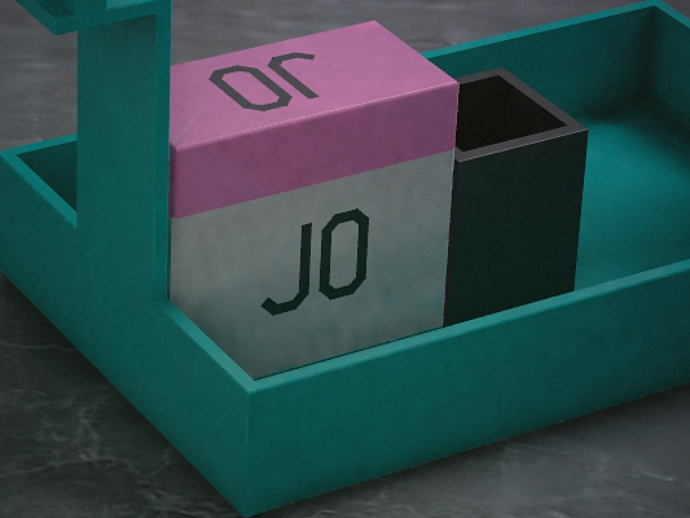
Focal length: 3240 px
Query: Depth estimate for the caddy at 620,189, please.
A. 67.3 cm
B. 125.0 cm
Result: A. 67.3 cm
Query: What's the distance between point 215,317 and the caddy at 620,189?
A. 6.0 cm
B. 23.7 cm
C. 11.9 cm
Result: C. 11.9 cm
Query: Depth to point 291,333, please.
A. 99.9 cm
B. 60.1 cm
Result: B. 60.1 cm
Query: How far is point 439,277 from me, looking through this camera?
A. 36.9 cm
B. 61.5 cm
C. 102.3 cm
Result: B. 61.5 cm
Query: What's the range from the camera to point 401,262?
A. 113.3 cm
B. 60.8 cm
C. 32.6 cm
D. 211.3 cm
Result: B. 60.8 cm
